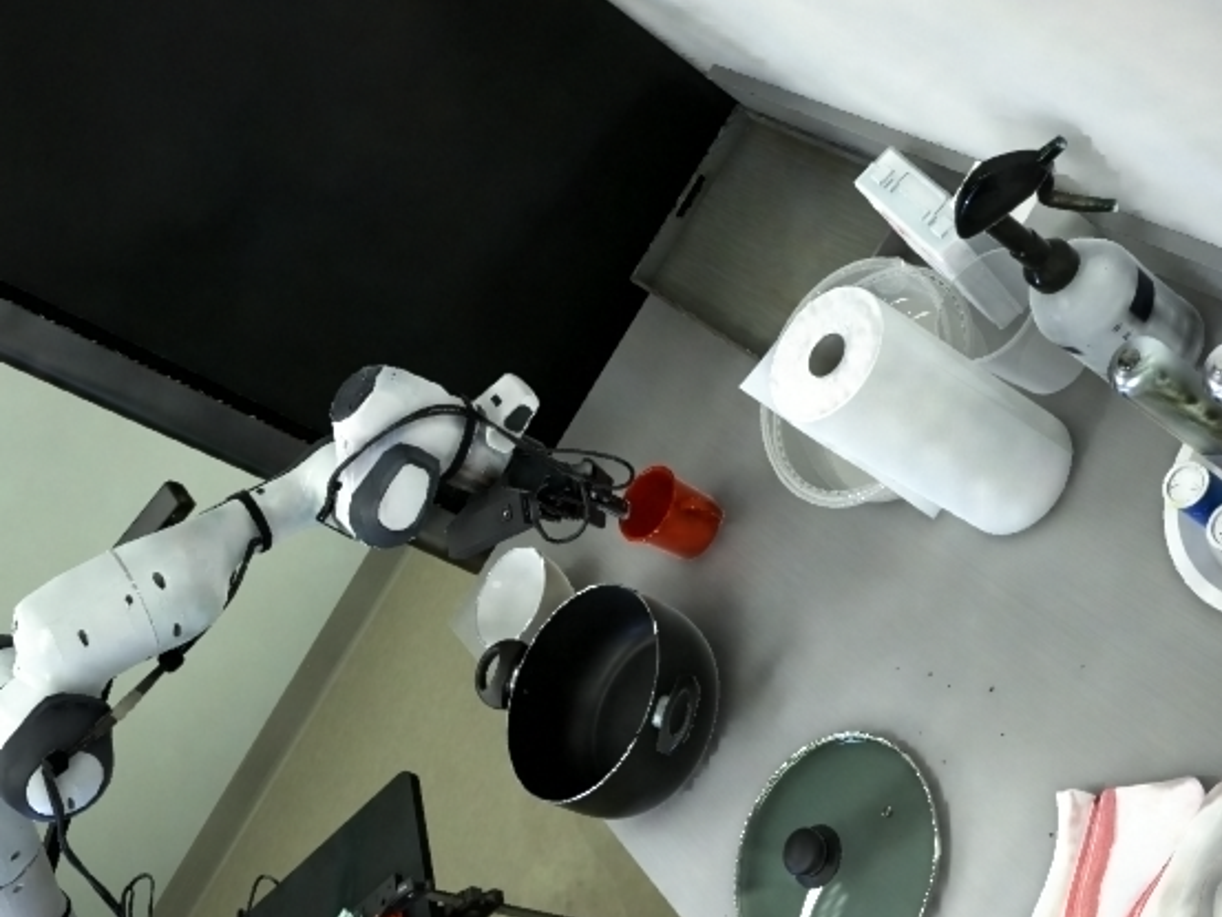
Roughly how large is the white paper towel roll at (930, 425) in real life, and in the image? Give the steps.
Actual span ≈ 30.3 cm
Edges: (786, 328), (1051, 507)
Apparent span = √((1051 - 786)² + (507 - 328)²) = 320 px
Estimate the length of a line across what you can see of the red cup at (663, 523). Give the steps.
Actual span ≈ 8.0 cm
Edges: (649, 545), (690, 486)
Apparent span = √((690 - 649)² + (545 - 486)²) = 72 px
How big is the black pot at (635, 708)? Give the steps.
Actual span ≈ 26.1 cm
Edges: (510, 765), (709, 643)
Apparent span = √((709 - 510)² + (765 - 643)²) = 233 px
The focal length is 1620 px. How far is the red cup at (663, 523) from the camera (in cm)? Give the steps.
Depth = focal length × actual span / apparent span = 1620 × 8.0 / 72 = 180.0 cm
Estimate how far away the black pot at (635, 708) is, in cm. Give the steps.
Depth = focal length × actual span / apparent span = 1620 × 26.1 / 233 = 181.5 cm
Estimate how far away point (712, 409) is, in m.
1.925
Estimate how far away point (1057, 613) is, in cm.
144.8
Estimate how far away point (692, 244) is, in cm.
208.0
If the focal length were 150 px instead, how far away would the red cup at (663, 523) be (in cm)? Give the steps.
Depth = focal length × actual span / apparent span = 150 × 8.0 / 72 = 16.7 cm
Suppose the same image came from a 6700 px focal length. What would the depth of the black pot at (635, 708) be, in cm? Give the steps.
Depth = focal length × actual span / apparent span = 6700 × 26.1 / 233 = 750.5 cm
